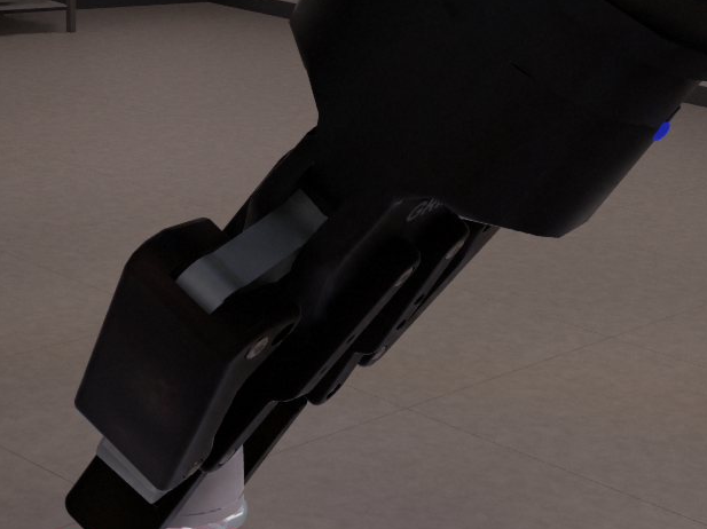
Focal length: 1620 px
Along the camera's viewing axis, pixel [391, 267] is 33.0 cm out.
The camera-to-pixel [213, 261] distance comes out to 29.9 cm.
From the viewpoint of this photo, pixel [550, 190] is 30.8 cm away.
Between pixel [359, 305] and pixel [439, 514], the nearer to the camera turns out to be pixel [359, 305].
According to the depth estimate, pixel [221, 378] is 29.7 cm from the camera.
